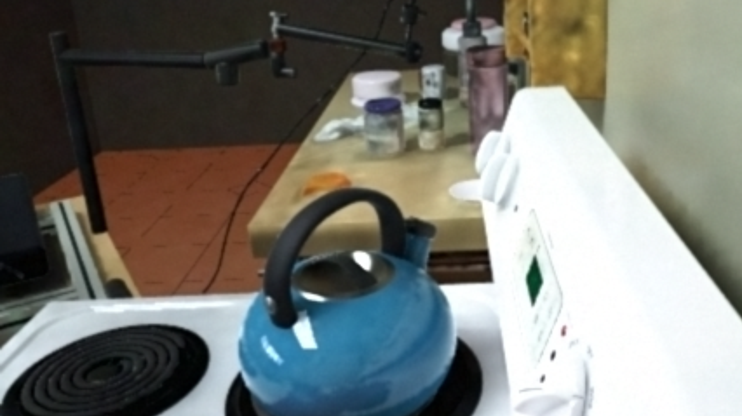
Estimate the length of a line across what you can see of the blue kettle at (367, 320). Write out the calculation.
True span ≈ 18.4 cm
Edges: (263, 280), (454, 354)
Span in the image = √((454 − 263)² + (354 − 280)²) = 205 px
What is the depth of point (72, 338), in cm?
79.5
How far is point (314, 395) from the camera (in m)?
0.577
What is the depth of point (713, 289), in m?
0.351
